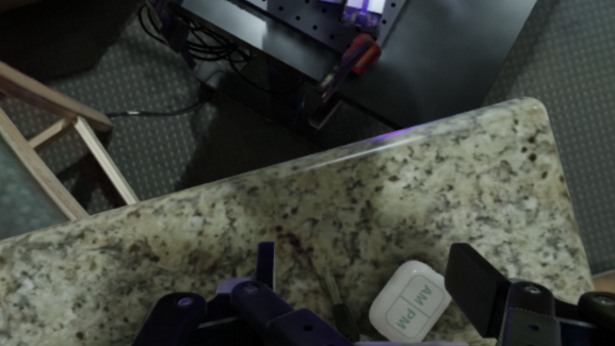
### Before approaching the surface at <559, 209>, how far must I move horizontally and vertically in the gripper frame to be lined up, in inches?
Right 7.0 inches; down 0.8 inches

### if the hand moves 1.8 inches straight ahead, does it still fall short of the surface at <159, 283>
Yep

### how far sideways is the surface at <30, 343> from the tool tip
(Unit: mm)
Left 225 millimetres

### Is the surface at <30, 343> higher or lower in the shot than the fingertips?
Lower

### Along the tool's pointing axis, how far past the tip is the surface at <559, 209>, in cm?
~12.1 centimetres

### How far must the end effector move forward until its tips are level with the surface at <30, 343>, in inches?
~3.5 inches

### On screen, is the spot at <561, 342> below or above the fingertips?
Below

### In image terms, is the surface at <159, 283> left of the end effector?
Yep

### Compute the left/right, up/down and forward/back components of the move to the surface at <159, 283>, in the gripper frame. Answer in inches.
Left 5.0 inches; down 2.8 inches; forward 4.1 inches

